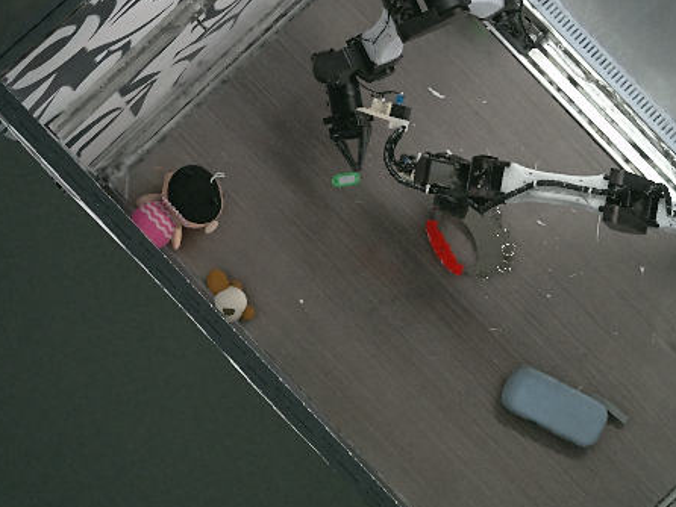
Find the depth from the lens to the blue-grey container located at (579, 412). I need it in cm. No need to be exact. 362
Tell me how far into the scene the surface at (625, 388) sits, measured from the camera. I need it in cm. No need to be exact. 366
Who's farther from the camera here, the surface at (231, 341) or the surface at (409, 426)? surface at (409, 426)
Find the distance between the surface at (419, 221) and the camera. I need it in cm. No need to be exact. 370
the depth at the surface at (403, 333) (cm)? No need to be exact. 368
